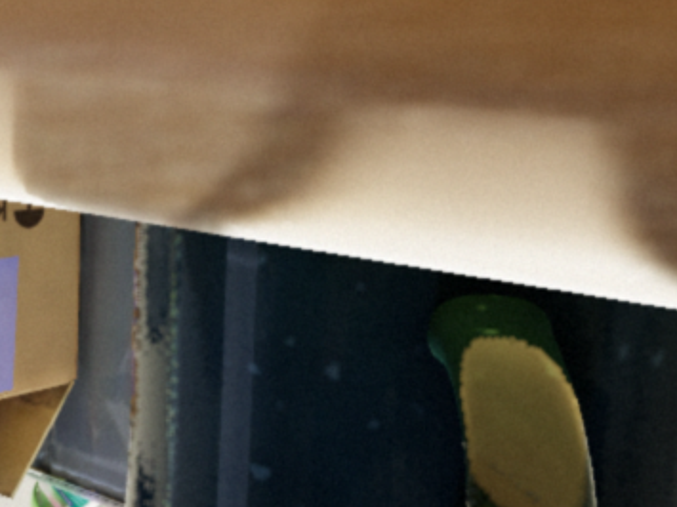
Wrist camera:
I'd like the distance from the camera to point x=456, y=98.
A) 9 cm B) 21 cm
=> A
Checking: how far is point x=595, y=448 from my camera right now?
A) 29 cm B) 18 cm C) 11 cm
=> B
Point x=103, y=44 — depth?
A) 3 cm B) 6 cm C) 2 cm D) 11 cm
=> D
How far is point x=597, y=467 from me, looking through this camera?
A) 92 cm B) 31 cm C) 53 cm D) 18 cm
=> D
